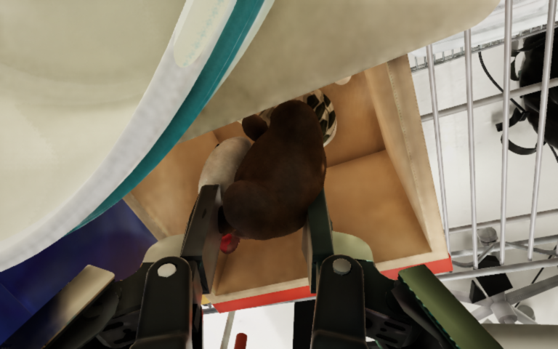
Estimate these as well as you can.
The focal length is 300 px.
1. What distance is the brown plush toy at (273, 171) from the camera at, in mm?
105 millimeters
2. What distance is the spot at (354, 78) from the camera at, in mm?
170 millimeters
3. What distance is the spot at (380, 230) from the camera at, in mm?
138 millimeters
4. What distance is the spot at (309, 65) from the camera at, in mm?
73 millimeters
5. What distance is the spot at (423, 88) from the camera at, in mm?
878 millimeters
